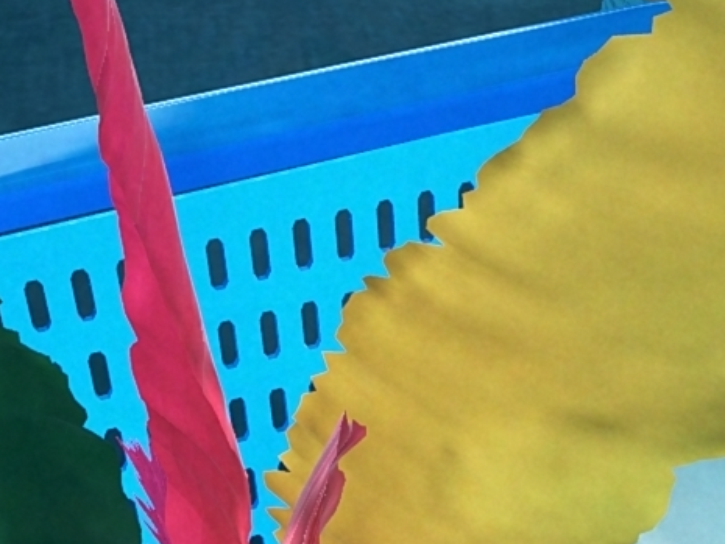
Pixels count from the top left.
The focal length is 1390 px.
**Depth of the colorful feather toy at (679, 310) from the viewer?**
121 mm

**Point (721, 281) closer than point (78, 63)? (Y/N)**
Y

**Does the camera see point (217, 480) from a shorter distance than point (538, 151)? (Y/N)**
N

**Find the distance between point (660, 92) and the camera.**
110 mm

**Estimate depth: point (624, 17).**
250 mm

